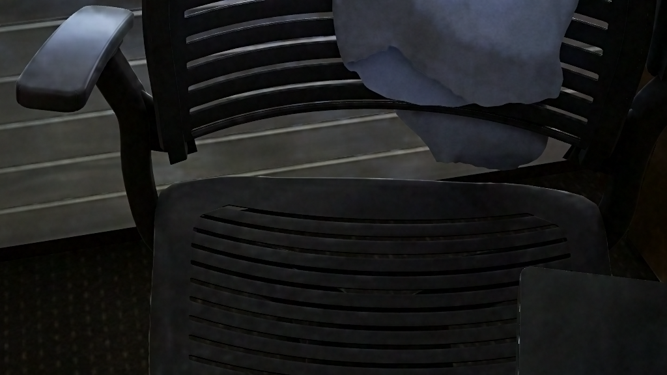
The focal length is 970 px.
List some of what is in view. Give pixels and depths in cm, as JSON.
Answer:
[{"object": "black chair", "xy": [197, 250], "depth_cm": 100.3}]

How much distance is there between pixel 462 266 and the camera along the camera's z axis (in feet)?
3.40

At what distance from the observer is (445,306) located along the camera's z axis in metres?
1.00

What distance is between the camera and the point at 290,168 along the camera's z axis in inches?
58.33

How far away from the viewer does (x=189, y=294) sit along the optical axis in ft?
3.12

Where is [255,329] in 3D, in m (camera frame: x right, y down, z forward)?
(-0.076, 0.139, 0.948)

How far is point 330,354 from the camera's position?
0.94 metres

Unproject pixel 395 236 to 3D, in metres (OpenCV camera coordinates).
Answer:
(0.068, 0.054, 1.074)

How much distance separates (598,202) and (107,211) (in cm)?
88.0

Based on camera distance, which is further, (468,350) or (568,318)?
(468,350)

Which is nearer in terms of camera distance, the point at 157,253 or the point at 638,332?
the point at 638,332

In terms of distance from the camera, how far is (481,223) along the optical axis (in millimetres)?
1080

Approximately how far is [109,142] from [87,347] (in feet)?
1.12

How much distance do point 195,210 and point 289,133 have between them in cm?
40.3

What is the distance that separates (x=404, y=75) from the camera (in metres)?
0.95

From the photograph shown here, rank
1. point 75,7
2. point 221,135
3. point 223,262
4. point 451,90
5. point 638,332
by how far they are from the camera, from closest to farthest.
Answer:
point 638,332 < point 451,90 < point 223,262 < point 75,7 < point 221,135

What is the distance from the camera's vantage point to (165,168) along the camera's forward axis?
4.654ft

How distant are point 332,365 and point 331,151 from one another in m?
0.59
